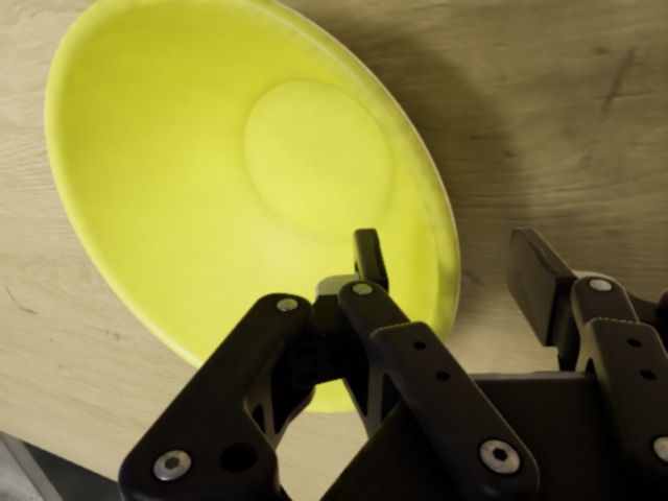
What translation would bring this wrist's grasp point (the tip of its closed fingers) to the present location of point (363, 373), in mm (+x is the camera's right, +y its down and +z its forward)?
(-28, 30, -44)

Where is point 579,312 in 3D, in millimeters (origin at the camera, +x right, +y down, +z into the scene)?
(56, 14, 116)

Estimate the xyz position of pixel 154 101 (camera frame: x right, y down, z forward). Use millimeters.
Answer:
(-75, -63, 215)

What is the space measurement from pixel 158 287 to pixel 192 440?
0.174 meters

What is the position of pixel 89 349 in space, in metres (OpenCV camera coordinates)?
(-0.219, 0.088, 0.457)

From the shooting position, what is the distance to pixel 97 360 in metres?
0.461

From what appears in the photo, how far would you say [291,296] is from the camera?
0.122 meters

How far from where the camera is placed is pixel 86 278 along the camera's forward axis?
15.51 inches

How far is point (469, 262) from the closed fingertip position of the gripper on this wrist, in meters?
0.066

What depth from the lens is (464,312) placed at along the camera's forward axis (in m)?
0.248

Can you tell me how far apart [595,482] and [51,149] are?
0.210 meters

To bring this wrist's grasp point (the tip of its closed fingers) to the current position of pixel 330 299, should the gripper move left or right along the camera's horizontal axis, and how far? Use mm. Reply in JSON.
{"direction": "left", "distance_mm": 37}

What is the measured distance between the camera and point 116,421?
51.6 cm

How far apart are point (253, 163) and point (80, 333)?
290 mm

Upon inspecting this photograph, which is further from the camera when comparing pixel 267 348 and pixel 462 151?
pixel 462 151

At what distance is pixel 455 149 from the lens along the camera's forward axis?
20.7 cm

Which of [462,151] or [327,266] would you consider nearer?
[462,151]

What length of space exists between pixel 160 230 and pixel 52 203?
163 millimetres

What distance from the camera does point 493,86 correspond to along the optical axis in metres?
0.188

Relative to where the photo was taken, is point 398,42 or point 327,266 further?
point 327,266

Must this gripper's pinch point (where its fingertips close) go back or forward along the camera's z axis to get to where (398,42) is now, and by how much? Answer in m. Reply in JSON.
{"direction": "forward", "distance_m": 0.024}

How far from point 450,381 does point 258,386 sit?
0.037 meters

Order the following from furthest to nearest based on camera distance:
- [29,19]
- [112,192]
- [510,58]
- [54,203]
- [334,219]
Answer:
[54,203]
[29,19]
[334,219]
[112,192]
[510,58]

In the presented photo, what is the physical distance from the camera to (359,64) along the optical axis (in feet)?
0.429

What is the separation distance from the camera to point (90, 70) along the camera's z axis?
183 millimetres

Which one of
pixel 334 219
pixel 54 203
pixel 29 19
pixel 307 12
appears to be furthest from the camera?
pixel 54 203

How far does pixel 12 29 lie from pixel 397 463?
323 mm
